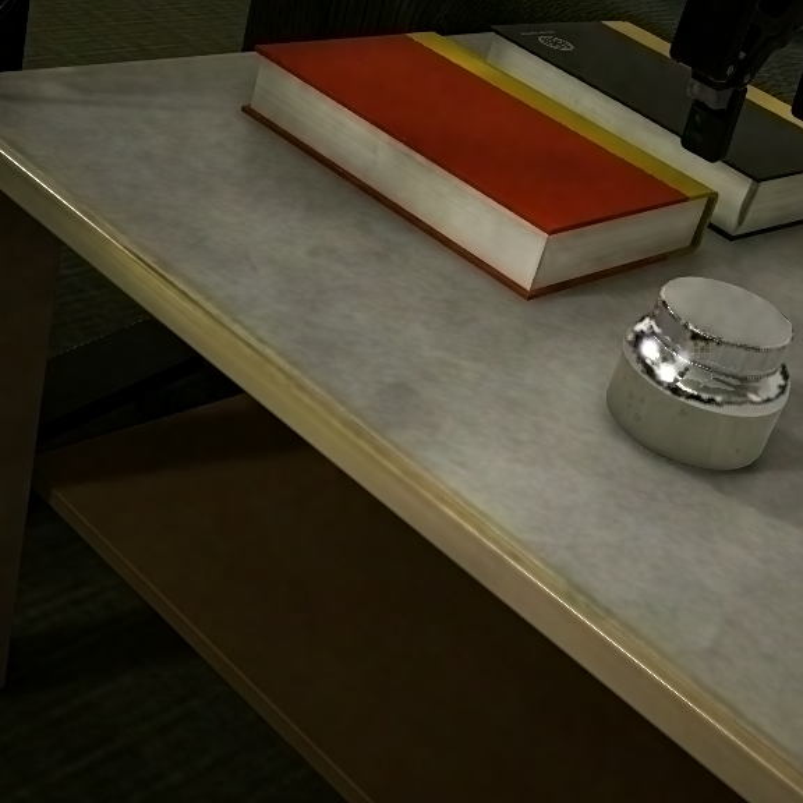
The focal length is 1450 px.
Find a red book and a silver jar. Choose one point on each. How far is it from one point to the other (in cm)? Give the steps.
Red book: at (594, 216), depth ≈ 77.0 cm
Silver jar: at (678, 421), depth ≈ 64.6 cm
Gap across the image ≈ 10.6 cm
Depth gap = 77.0 − 64.6 = 12.4 cm
Distance = √(gap across the image² + depth gap²) = √(10.6² + 12.4²) = 16.3 cm
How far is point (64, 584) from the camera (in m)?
1.14
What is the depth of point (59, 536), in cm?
119.0
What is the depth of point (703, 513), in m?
0.63
